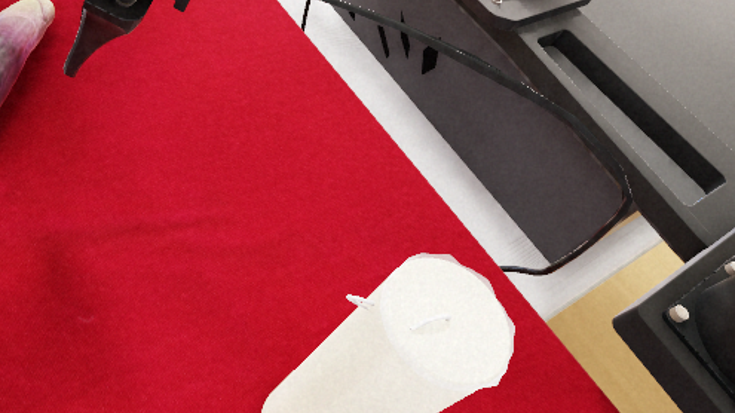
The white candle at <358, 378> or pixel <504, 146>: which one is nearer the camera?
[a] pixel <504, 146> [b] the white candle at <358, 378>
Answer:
[b] the white candle at <358, 378>
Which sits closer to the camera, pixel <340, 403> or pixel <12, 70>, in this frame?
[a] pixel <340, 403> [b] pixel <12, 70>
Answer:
[a] pixel <340, 403>
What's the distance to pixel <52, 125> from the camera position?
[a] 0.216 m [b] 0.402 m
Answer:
[b] 0.402 m
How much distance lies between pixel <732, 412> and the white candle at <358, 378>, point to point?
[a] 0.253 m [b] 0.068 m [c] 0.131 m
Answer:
[a] 0.253 m
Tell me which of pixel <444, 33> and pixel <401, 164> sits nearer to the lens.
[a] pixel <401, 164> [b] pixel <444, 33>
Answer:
[a] pixel <401, 164>
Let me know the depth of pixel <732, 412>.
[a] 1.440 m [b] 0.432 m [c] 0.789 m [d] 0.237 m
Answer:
[b] 0.432 m
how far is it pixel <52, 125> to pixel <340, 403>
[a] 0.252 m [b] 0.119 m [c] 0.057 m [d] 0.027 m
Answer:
[a] 0.252 m
